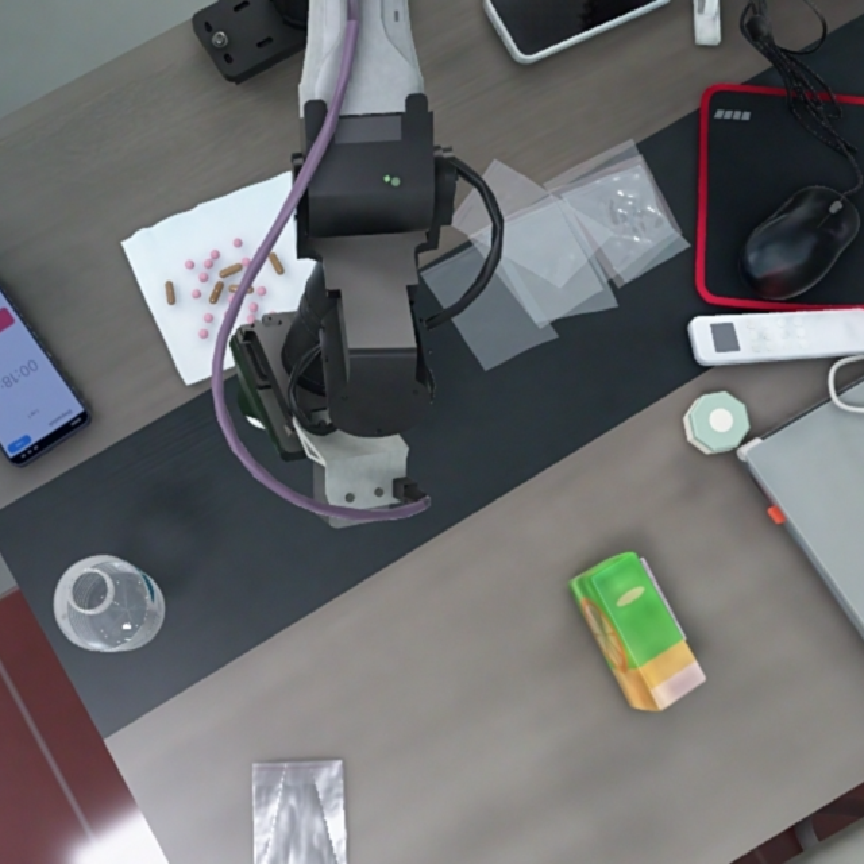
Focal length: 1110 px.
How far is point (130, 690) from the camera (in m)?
0.86
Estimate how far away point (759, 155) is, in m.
0.96
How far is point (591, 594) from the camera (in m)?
0.83
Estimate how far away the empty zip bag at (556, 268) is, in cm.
94.2
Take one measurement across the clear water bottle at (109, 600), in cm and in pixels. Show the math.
Actual size ≈ 6.3 cm
Edge pixels: (109, 556), (109, 652)
Size in pixels = 652 − 556 = 96 px
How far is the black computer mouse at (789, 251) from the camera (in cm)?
92.6
